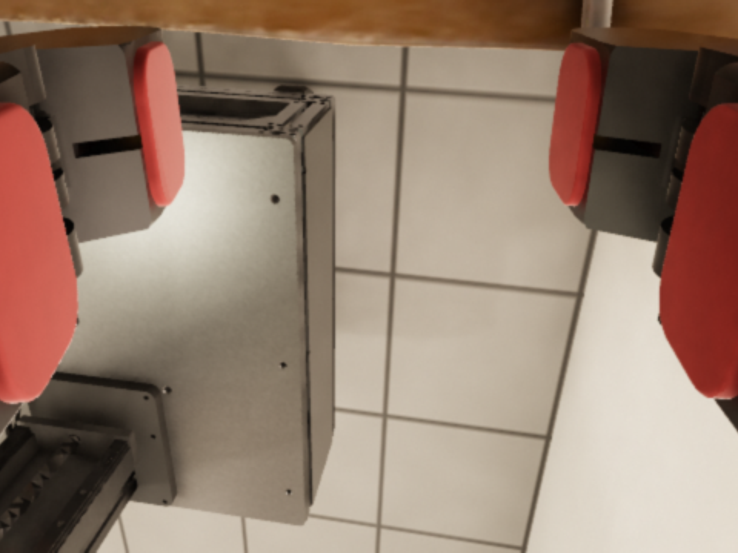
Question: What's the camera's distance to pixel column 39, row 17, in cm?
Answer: 19.9 centimeters.

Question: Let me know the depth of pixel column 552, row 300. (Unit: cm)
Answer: 104.8 centimeters.

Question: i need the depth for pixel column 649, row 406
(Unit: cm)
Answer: 65.6 centimeters.

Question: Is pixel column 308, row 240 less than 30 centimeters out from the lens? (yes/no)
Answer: No.

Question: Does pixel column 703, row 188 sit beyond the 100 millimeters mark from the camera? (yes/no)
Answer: No.

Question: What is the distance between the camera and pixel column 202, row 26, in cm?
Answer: 19.2 centimeters.

